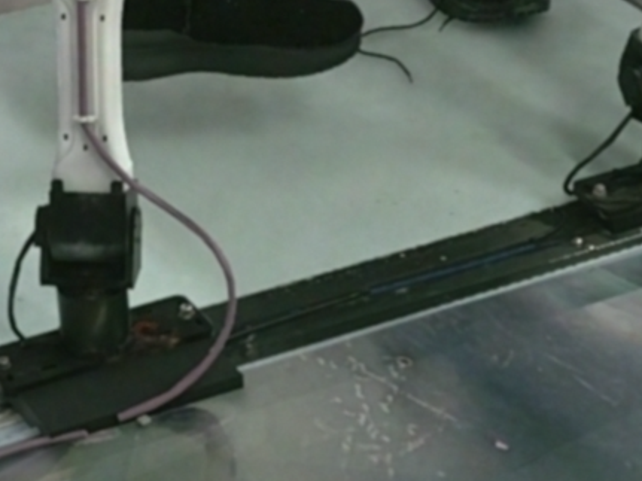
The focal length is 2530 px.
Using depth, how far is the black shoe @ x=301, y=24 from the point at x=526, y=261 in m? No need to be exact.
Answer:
0.3
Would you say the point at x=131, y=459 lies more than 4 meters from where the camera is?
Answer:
no
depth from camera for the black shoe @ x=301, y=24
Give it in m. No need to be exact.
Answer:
2.5
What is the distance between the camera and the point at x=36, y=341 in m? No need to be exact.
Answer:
2.2
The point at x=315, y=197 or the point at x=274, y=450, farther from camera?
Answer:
point at x=315, y=197
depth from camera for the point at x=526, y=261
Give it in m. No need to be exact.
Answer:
2.4
